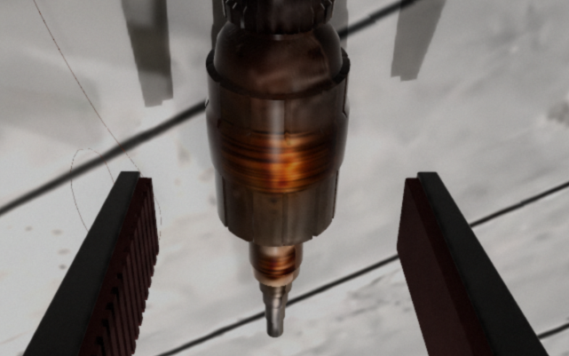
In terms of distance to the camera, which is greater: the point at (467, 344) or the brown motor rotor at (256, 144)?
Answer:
The farther one is the brown motor rotor at (256, 144).
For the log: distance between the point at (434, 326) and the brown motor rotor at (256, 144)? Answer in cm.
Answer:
About 5.4 cm apart.
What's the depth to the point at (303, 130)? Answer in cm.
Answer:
Its depth is about 14.1 cm.
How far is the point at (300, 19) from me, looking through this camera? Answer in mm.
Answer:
It's roughly 129 mm from the lens.
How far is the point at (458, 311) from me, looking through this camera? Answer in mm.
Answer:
I'd estimate 109 mm.
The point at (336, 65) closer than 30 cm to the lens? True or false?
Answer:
True.
